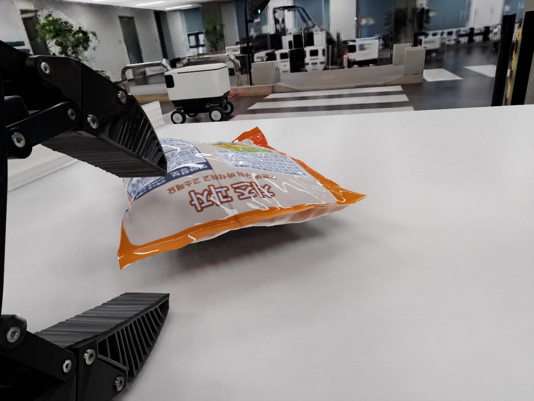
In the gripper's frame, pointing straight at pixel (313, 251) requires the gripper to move down.
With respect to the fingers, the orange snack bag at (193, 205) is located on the right.
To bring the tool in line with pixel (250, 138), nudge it right.
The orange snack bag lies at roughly 20.6 cm from the camera.
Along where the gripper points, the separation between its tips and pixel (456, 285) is 2.1 cm.
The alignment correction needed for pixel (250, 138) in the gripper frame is 2.2 cm to the right and 10.1 cm up.
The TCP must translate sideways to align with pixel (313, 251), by 8.9 cm to the right.
